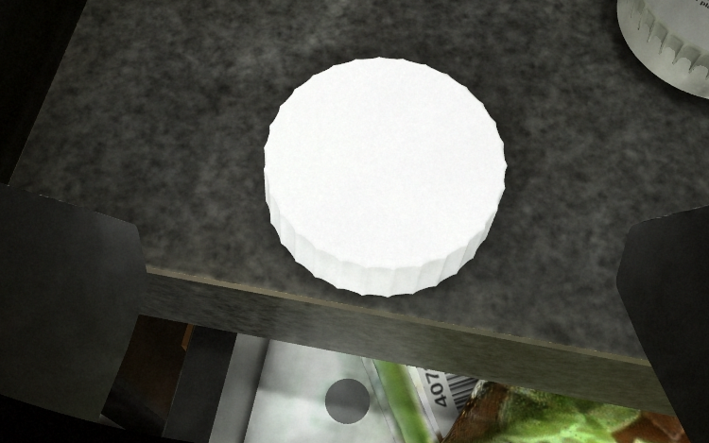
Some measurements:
What's the length of the vector from the white bottle cap at (358, 165) to pixel (515, 26)? In meters, please.
Answer: 0.067m.
Depth check: which is nearer the camera, the white bottle cap at (358, 165) or pixel (190, 304)?
Answer: The white bottle cap at (358, 165).
Any idea how far pixel (190, 304) is from pixel (495, 288)? In meters, please.
Answer: 0.073m.
Along the viewing direction, how far away is pixel (333, 86)? In meters, please.
Answer: 0.164m.
I need to know if pixel (495, 288) is closer than 0.1m to the camera.
Answer: No.
Give the depth of pixel (536, 153) relative to the camera. In meters, please.
Answer: 0.178m.
